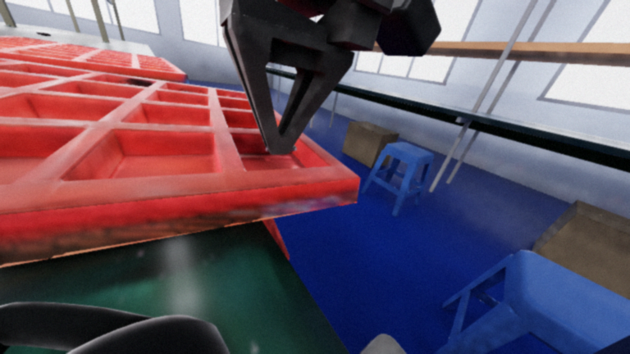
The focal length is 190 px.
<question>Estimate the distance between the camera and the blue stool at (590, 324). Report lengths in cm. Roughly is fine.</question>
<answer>42</answer>
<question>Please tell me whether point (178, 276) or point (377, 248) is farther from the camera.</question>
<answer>point (377, 248)</answer>
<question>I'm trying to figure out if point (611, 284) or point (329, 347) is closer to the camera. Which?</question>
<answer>point (329, 347)</answer>
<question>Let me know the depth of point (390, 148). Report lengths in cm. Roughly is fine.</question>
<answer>139</answer>
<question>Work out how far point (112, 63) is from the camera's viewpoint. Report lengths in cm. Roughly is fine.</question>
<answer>42</answer>
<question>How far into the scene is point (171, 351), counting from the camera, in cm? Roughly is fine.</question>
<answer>3</answer>
